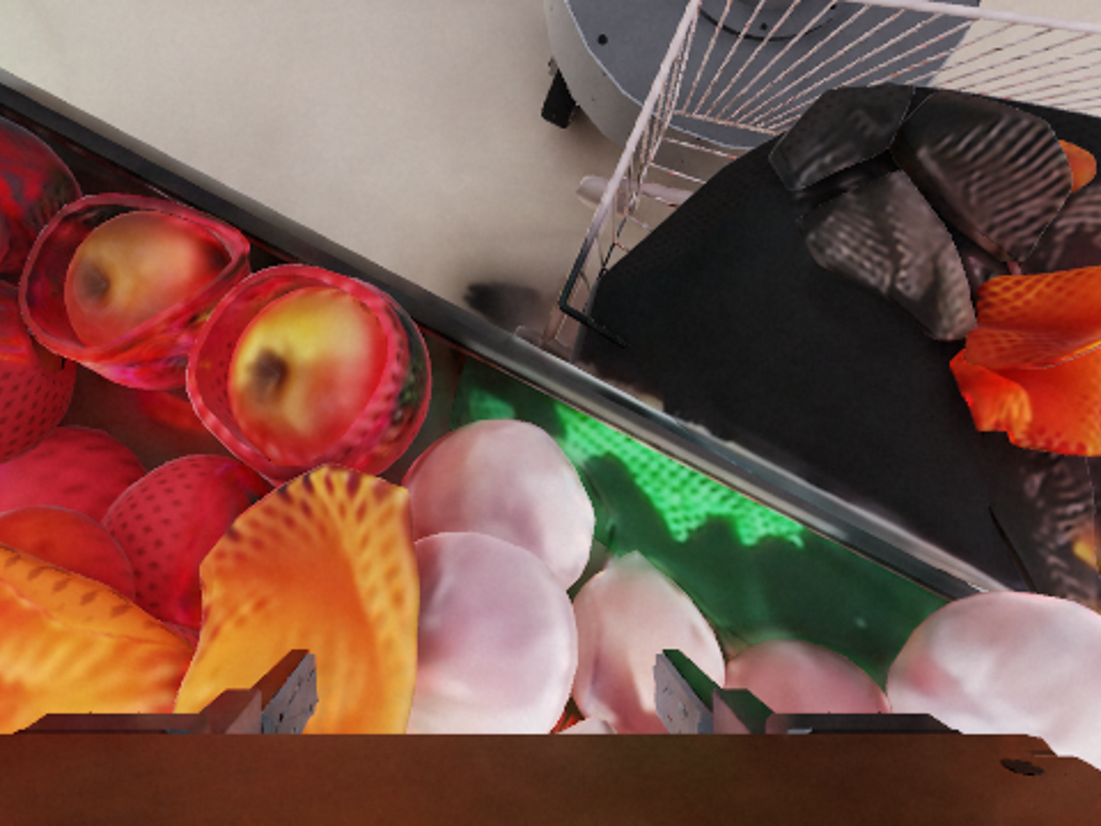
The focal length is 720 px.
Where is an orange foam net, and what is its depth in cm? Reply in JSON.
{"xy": [1042, 306], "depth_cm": 49.5}
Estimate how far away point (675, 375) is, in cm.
52.8
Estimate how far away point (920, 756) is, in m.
0.09
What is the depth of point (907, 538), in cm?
48.4
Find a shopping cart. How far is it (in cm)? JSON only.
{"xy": [595, 189], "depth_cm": 112.1}
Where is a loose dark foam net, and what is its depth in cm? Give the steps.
Pixel: (884, 216)
Edge pixels: (842, 193), (952, 339)
Apparent span = sqrt((952 - 842)^2 + (339 - 193)^2) = 183 px
Real span ≈ 13.1 cm
Distance = focal length * real span / apparent span = 720 * 13.1 / 183 = 51.5 cm
